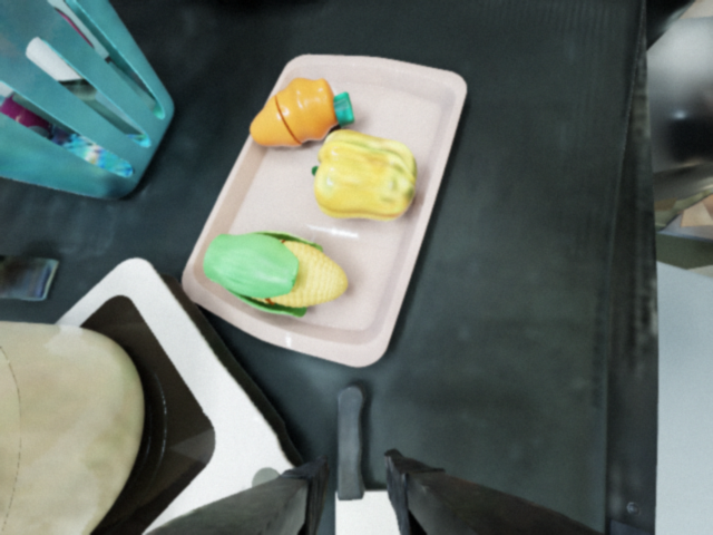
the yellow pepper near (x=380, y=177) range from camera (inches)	5
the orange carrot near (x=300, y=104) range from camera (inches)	6
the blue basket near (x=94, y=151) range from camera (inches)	9
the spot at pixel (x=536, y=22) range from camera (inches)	7
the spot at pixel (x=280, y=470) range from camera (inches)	4
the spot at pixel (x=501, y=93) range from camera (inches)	7
